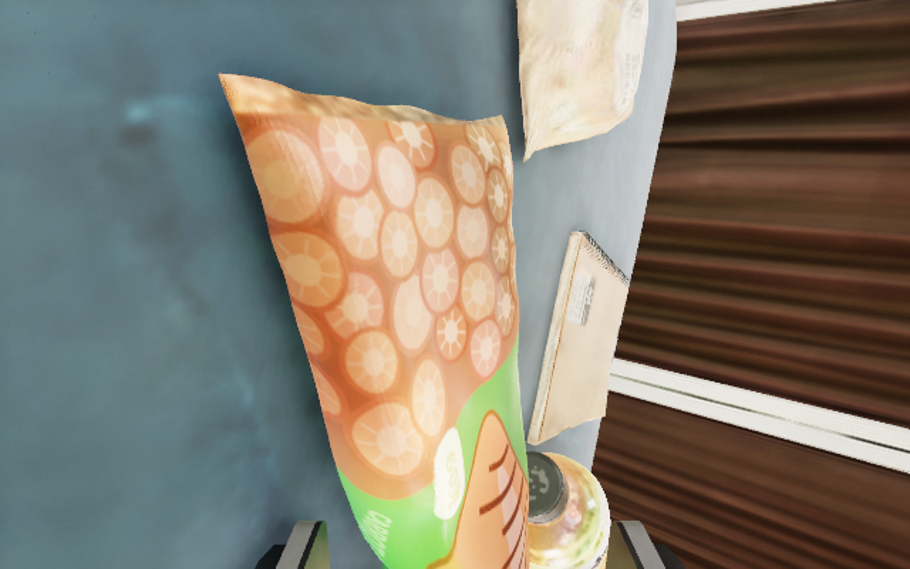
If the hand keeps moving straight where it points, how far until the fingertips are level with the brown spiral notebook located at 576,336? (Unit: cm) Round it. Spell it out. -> twenty-one centimetres
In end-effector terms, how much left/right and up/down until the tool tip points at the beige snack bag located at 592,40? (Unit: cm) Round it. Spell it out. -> right by six centimetres and up by fifteen centimetres
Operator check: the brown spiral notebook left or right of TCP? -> right
